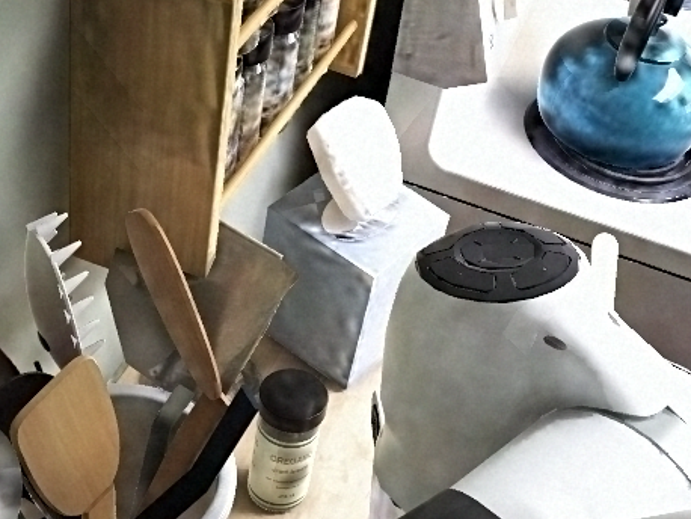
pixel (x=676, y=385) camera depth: 498 mm
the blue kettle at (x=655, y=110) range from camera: 1273 mm
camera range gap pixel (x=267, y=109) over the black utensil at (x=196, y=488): 191 mm
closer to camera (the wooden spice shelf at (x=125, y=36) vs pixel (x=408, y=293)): Pixel (x=408, y=293)
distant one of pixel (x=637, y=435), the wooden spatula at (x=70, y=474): The wooden spatula at (x=70, y=474)
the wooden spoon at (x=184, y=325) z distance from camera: 721 mm
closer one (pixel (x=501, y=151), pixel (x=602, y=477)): Pixel (x=602, y=477)
